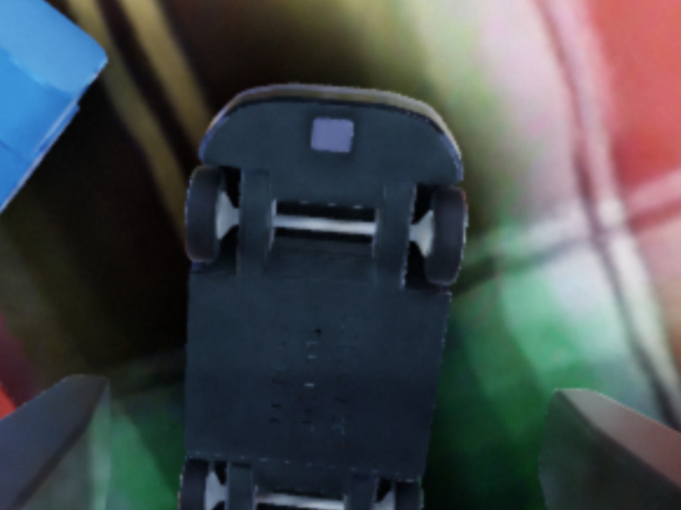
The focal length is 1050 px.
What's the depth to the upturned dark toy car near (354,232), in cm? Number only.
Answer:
10.9
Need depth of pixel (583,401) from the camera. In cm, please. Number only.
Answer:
10.6
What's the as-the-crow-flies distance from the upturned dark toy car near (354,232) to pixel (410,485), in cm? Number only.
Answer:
3.2
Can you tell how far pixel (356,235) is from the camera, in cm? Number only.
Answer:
11.2
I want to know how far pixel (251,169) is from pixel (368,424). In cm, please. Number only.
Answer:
3.2
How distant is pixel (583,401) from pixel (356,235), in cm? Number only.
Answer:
2.9
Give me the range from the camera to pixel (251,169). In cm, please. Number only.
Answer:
10.5
